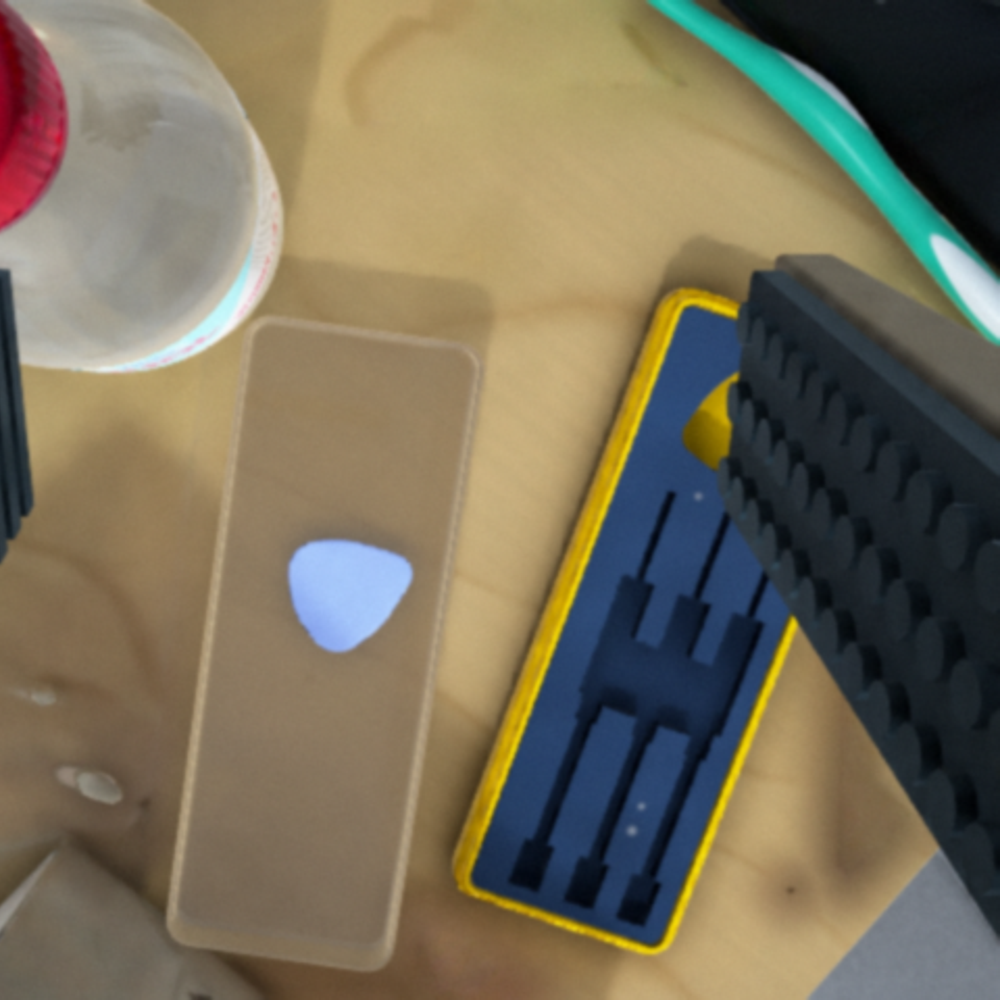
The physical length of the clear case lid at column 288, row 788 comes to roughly 0.17m.
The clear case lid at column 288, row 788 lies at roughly 0.35m from the camera.
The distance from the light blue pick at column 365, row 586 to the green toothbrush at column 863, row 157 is 0.16m.
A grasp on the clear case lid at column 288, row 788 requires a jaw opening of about 0.06m.
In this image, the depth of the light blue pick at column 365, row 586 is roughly 0.34m.
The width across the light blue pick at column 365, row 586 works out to 0.03m.
